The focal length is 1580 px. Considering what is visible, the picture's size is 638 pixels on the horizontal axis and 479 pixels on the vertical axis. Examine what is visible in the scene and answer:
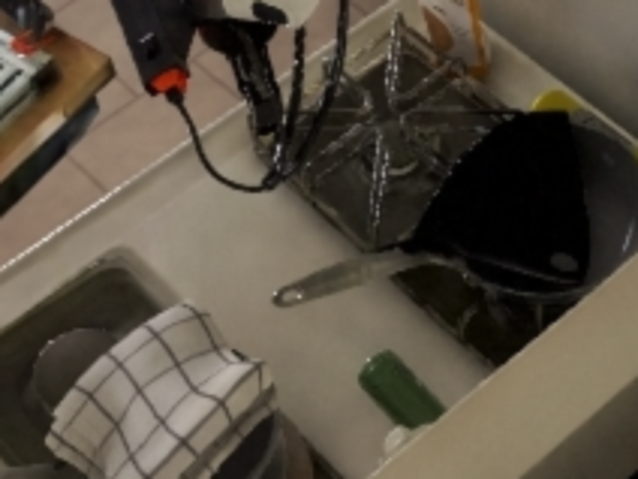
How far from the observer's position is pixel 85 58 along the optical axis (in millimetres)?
2021

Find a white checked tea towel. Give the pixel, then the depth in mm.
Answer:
(115,420), 1300 mm

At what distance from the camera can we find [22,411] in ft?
5.039

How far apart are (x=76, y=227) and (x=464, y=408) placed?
61.5 centimetres

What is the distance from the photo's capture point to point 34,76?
196.2 centimetres

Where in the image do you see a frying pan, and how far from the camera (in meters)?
(624, 194), 1.508 meters

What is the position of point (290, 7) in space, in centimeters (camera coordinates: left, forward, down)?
(2.4, 129.8, -19.1)

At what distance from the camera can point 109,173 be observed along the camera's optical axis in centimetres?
287.7

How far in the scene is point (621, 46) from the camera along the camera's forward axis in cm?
158.1

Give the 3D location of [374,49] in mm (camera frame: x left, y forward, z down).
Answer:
(-61, 1730, -209)

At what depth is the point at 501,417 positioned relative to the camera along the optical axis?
1.137 m

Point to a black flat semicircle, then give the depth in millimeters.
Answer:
(522, 218), 1506 millimeters

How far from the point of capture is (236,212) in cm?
162.6

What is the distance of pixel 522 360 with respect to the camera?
115.3cm
